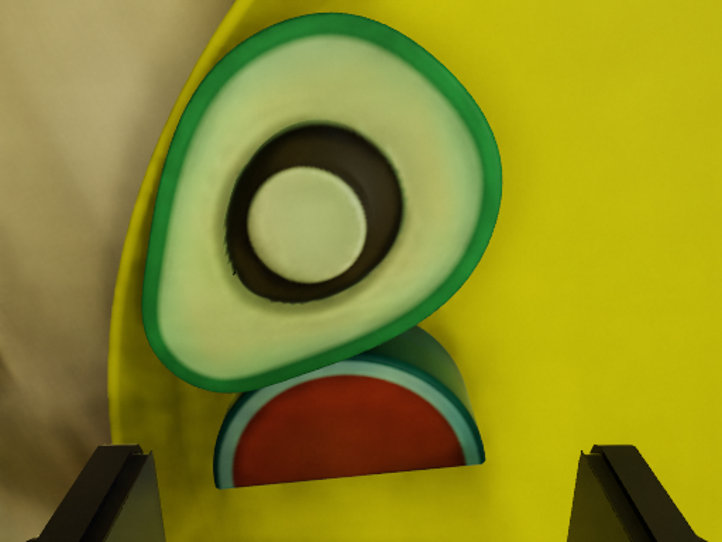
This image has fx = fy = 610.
Horizontally speaking, is point <664, 31> right of the tool tip? (Y/N)

Y

Distance from the end of the fingers to the green avocado, please. I need it in m.

0.053

You're trying to reach point <250, 134>. Move left or right?

left

Left or right: which way must the jaws travel to line up with point <268, 72>?

left

